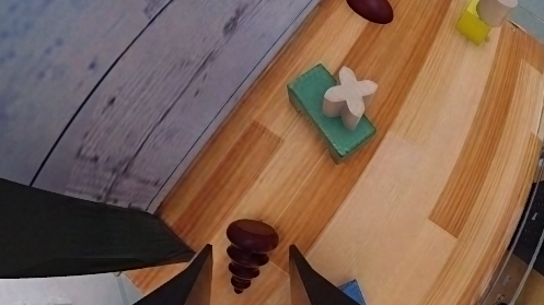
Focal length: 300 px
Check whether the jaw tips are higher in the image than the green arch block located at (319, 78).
no
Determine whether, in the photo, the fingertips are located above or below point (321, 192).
below
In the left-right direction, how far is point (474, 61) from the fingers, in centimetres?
right: 19.4 cm
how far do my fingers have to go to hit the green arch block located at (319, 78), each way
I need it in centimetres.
right: 4.5 cm, up: 9.8 cm, forward: 5.3 cm
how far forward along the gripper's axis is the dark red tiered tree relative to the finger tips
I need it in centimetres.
2.1 cm
